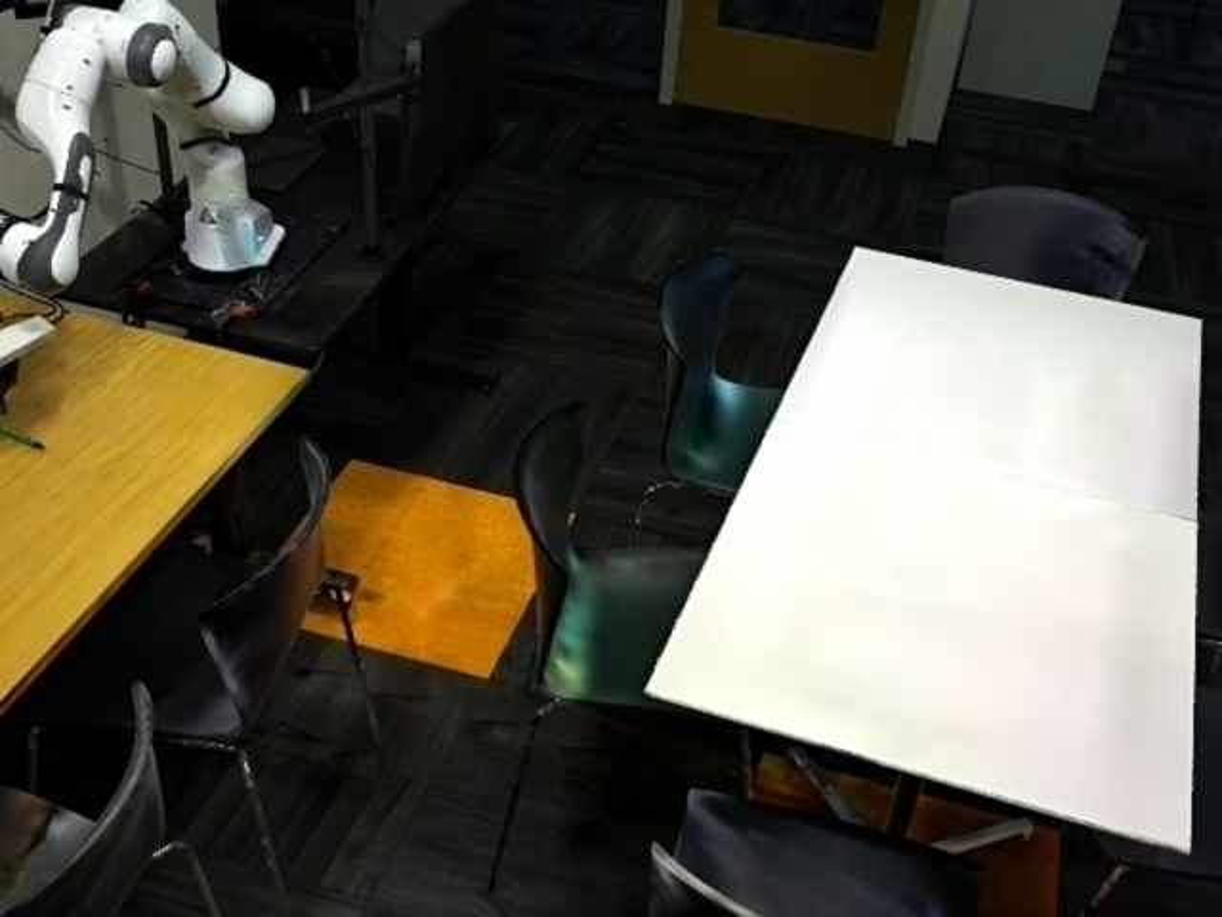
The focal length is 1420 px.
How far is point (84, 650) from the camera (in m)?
2.446
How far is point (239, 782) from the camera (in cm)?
280.4
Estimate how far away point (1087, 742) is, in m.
2.026
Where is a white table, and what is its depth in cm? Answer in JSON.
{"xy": [919, 556], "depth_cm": 234.3}
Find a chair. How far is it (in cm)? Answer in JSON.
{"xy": [619, 631], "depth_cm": 262.5}
